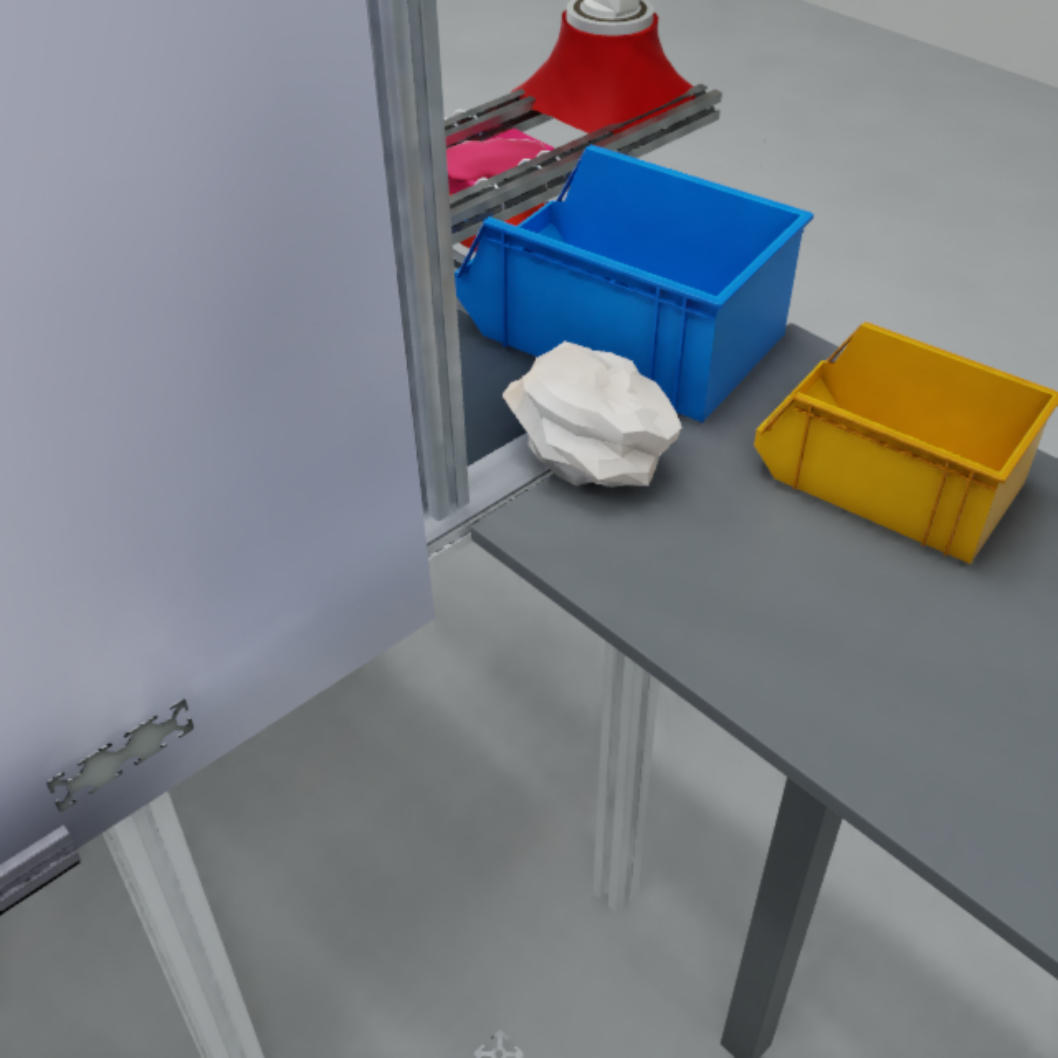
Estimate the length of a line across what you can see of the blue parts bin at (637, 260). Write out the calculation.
Physical span ≈ 24.3 cm
Edge pixels: (517, 225), (785, 328)
Span in the image = √((785 − 517)² + (328 − 225)²) = 287 px
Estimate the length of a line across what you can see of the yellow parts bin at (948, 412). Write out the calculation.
Physical span ≈ 17.3 cm
Edge pixels: (797, 386), (1024, 483)
Span in the image = √((1024 − 797)² + (483 − 386)²) = 247 px
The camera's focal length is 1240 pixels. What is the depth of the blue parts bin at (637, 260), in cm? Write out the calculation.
Distance from the camera = focal length × physical span ÷ span in the image = 1240 × 24.3 ÷ 287 = 105.0 cm
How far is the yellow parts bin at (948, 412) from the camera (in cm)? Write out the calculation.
Distance from the camera = focal length × physical span ÷ span in the image = 1240 × 17.3 ÷ 247 = 86.9 cm
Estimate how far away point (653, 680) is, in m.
1.204
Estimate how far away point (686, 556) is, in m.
0.832
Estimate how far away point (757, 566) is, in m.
0.825
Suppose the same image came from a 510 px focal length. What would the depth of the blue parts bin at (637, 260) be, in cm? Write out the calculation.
Distance from the camera = focal length × physical span ÷ span in the image = 510 × 24.3 ÷ 287 = 43.2 cm
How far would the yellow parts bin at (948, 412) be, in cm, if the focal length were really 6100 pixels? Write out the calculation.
Distance from the camera = focal length × physical span ÷ span in the image = 6100 × 17.3 ÷ 247 = 427.2 cm
